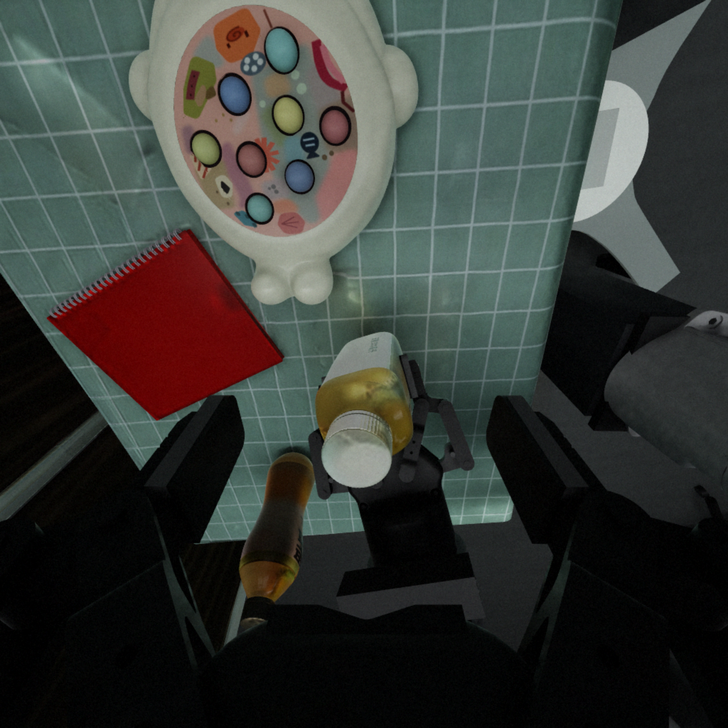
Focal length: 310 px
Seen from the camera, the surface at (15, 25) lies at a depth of 248 mm.
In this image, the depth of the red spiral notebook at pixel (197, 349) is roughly 377 mm.
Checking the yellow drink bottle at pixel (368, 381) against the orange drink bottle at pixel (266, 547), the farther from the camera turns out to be the orange drink bottle.
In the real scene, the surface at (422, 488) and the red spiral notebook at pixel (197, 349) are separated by 300 mm, point to point.
